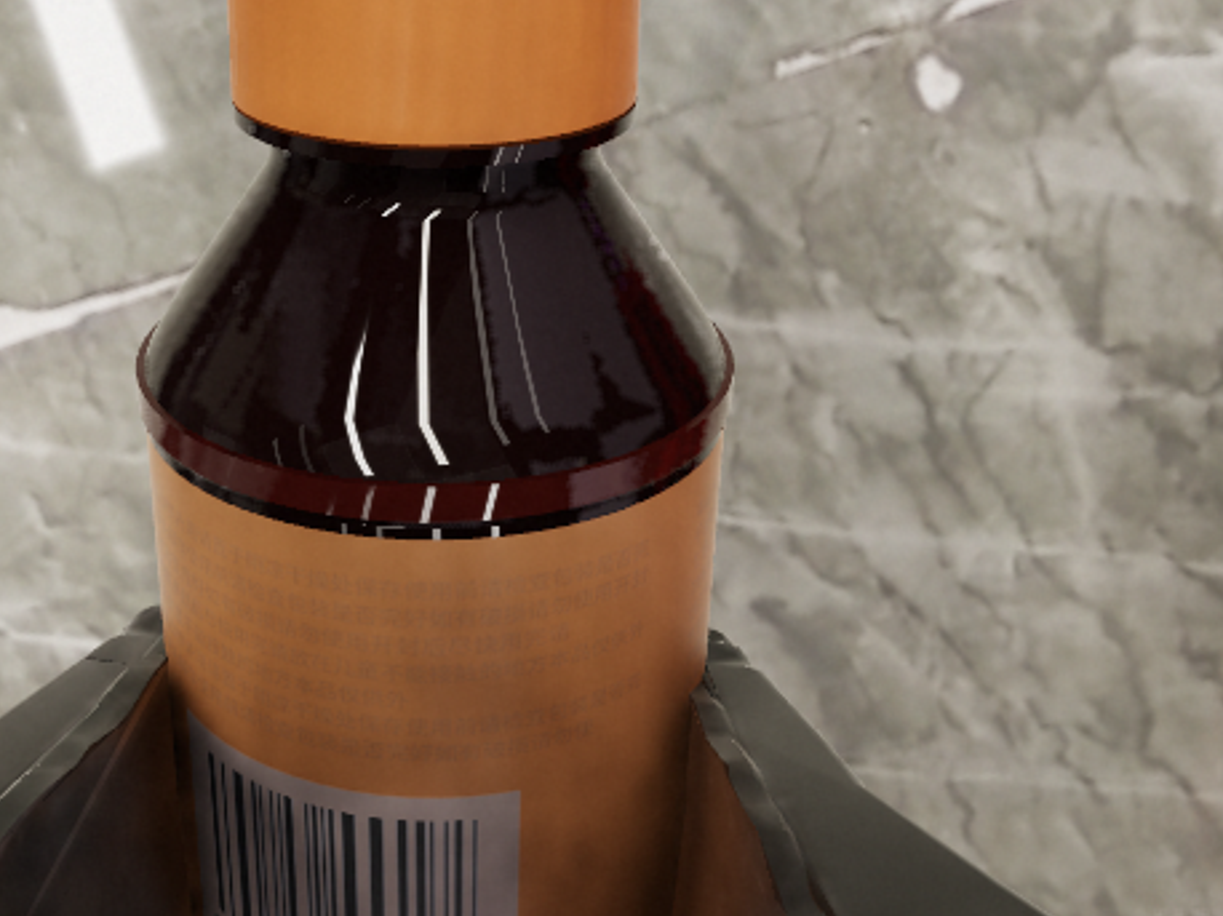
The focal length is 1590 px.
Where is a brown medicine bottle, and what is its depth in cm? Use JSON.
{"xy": [500, 604], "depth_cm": 10.4}
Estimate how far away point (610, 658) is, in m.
0.109
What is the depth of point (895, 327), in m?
0.226
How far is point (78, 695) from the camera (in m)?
0.113
